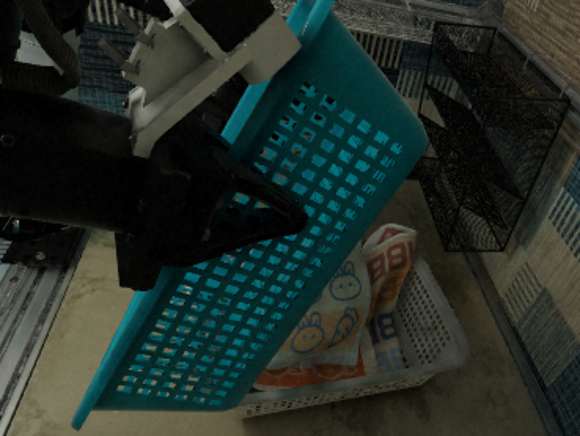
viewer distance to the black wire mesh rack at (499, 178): 0.74 meters
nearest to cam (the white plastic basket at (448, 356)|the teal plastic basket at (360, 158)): the teal plastic basket
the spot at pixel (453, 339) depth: 0.61 meters
